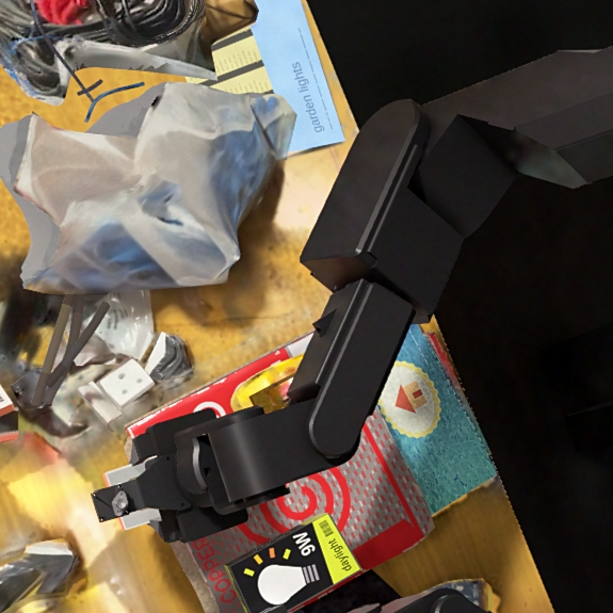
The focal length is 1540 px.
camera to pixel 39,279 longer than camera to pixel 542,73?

Yes.

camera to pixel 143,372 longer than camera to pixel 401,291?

Yes.

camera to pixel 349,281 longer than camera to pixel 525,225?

No.

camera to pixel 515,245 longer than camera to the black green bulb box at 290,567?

Yes.

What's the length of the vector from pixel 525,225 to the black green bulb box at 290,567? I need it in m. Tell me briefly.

The distance is about 0.86 metres.

